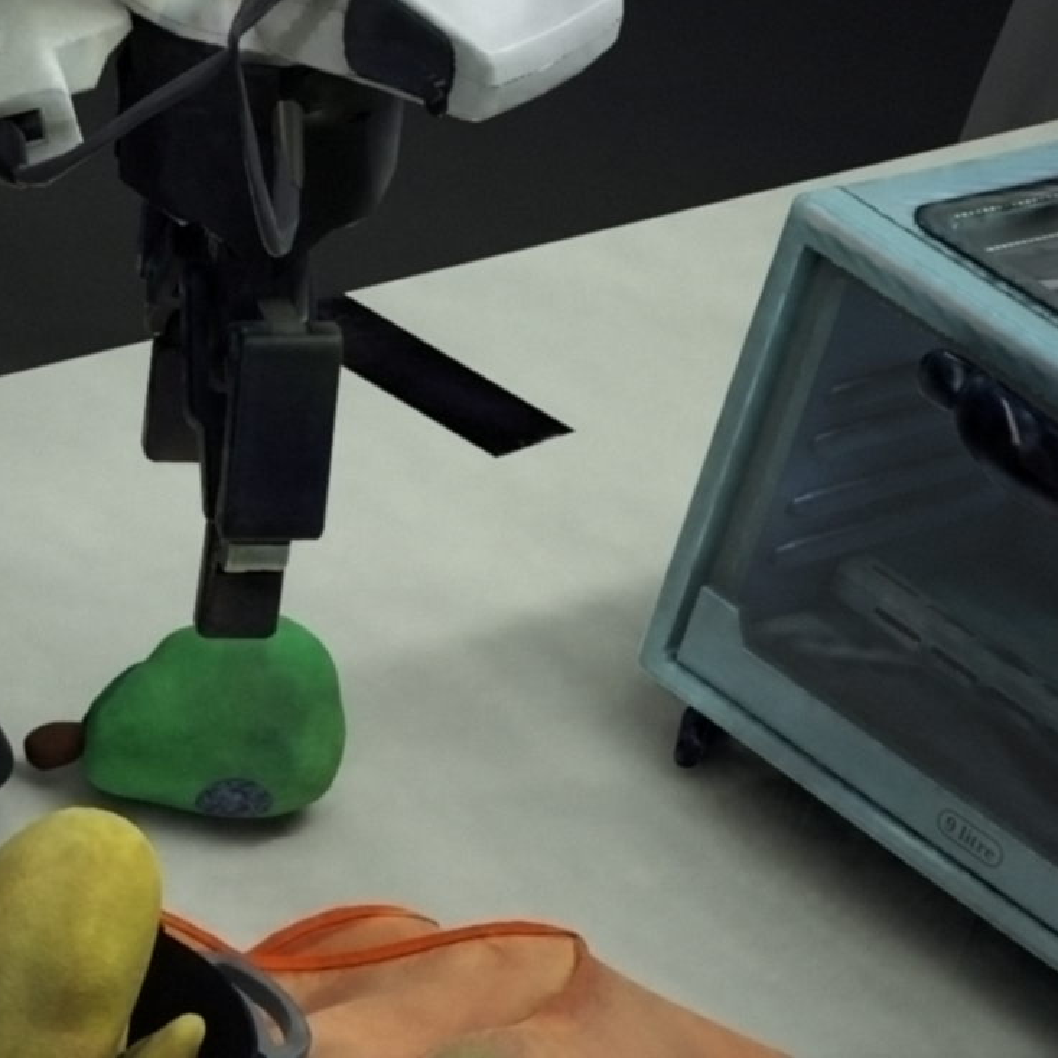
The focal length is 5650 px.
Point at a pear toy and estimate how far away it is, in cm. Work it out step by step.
Location: (197, 693)
Endpoints: (23, 744), (343, 708)
Size in pixels = √((343 - 23)² + (744 - 708)²) = 322 px
Real size ≈ 9.7 cm
Distance = focal length × real size / size in pixels = 5650 × 9.7 / 322 = 170.2 cm
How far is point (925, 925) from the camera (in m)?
1.782
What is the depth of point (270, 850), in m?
1.715
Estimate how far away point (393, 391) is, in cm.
202.9
